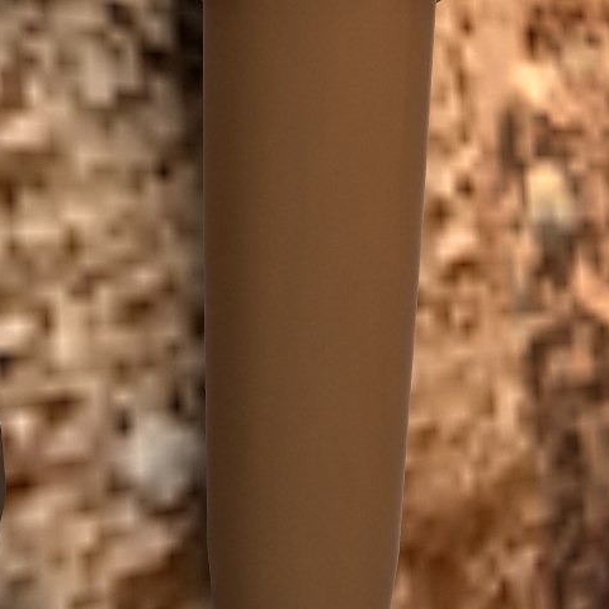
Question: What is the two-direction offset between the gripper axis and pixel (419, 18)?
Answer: right by 1.5 centimeters and up by 4.1 centimeters

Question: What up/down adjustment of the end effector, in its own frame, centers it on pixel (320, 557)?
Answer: down by 3.2 centimeters

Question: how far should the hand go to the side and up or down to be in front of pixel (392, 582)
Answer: right by 1.3 centimeters and down by 4.1 centimeters

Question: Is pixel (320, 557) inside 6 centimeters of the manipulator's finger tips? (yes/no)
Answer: yes

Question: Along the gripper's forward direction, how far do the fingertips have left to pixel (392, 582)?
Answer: roughly 3.7 centimeters

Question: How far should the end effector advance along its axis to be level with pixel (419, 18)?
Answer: roughly 5.8 centimeters

